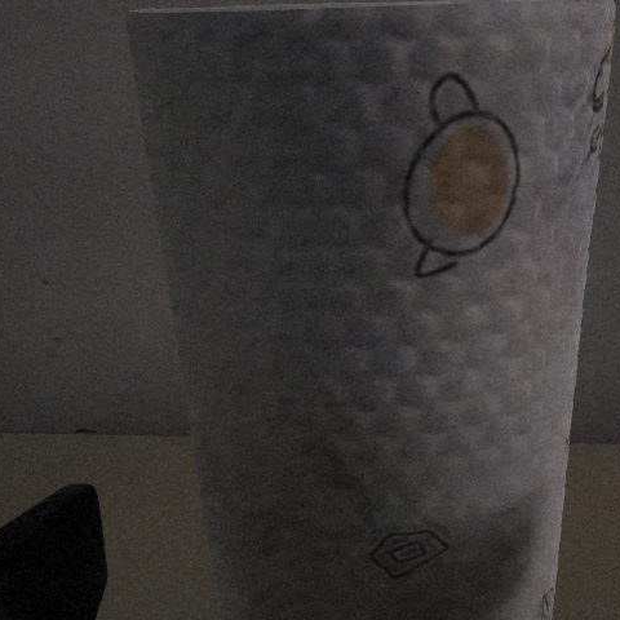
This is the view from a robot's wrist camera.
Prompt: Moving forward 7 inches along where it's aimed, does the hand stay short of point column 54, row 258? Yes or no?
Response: Yes.

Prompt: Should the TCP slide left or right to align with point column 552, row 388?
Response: In the photo, point column 552, row 388 is found to the right of the gripper.

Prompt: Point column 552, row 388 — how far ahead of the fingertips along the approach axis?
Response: Ignoring sideways offset, point column 552, row 388 is ahead of the fingertips along the tool axis by 0.6 centimeters.

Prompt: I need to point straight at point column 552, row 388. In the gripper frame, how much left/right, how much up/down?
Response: To center point column 552, row 388 on the tool axis, the gripper moves 2.9 centimeters to the right and 2.4 centimeters up.

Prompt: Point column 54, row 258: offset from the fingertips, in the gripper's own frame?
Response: Using the gripper's own axes, the move from the fingertips to point column 54, row 258 is 18.2 centimeters to the left, 1.7 centimeters down and 27.4 centimeters forward.

